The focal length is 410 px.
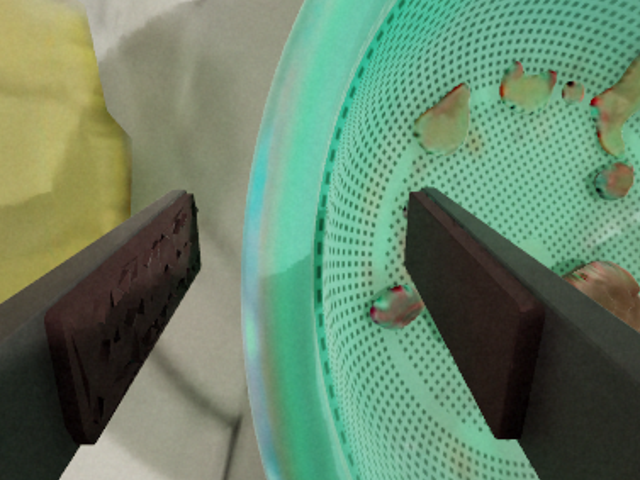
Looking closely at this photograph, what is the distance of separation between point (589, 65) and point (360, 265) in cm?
15.6

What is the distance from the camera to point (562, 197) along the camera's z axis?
0.213 meters

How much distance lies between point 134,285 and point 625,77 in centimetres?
24.7

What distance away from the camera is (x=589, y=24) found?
188mm

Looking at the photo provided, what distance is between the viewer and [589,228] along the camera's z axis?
0.713ft

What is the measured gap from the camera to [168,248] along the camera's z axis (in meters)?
0.078

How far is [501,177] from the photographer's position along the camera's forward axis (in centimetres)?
20.3

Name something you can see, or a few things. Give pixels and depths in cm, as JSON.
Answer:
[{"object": "food scrap", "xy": [611, 189], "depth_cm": 21.0}]

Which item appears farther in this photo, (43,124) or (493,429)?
(43,124)

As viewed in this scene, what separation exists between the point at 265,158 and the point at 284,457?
54 mm

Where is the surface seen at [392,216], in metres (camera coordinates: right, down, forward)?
(0.032, -0.011, 0.180)

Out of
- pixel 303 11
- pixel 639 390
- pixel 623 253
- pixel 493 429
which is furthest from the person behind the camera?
pixel 623 253

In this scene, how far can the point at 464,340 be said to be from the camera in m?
0.063

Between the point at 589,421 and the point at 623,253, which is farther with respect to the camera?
the point at 623,253

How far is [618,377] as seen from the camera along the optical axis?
1.40 inches

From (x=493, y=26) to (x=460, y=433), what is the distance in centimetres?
18.0

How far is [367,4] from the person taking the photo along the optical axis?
8.1 cm

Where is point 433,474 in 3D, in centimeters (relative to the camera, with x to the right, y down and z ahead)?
(4.6, 9.5, 17.0)
